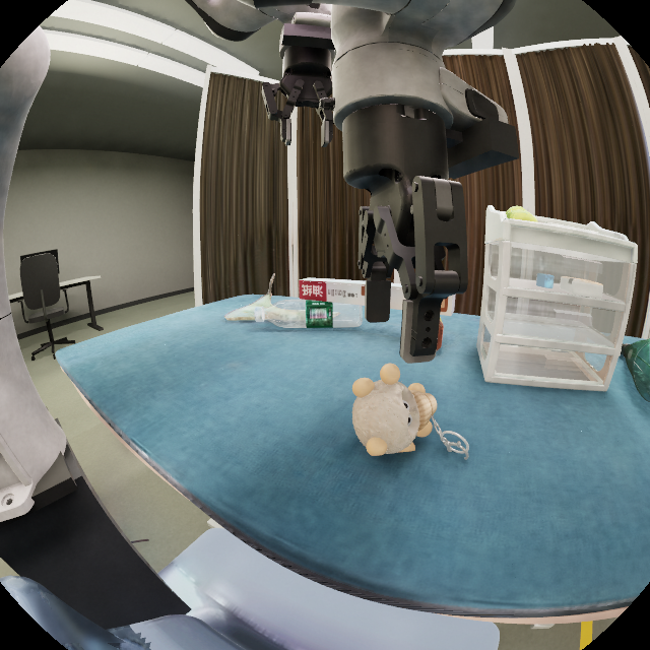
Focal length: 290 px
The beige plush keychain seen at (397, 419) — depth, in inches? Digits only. 7.9
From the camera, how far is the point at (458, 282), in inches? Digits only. 5.0
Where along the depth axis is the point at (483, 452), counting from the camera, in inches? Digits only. 8.5
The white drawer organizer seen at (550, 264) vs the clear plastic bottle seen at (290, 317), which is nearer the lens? white drawer organizer
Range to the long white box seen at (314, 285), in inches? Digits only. 22.8
